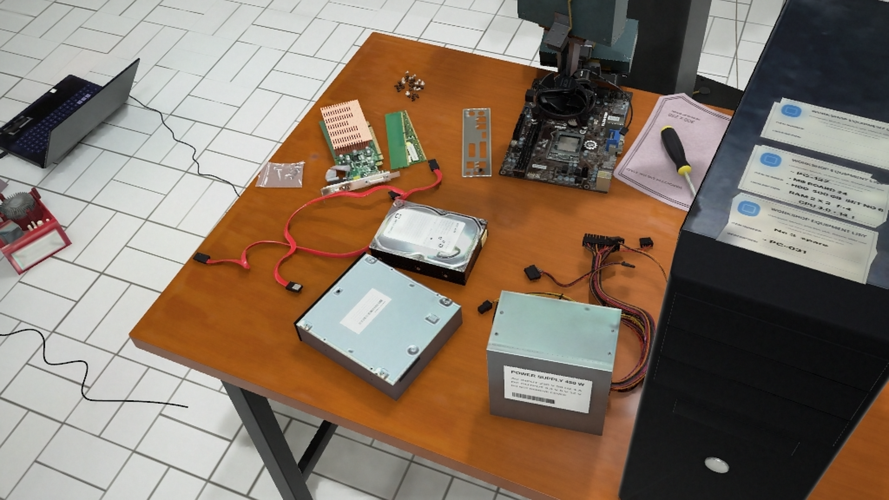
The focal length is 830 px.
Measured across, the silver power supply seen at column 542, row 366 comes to 0.14 m.
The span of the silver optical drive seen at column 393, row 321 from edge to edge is 0.17 m.
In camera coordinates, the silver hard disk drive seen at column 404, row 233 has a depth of 1.20 m.
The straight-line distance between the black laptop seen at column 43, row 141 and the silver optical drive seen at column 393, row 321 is 1.92 m.
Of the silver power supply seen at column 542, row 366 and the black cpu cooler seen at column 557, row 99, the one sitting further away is the black cpu cooler.
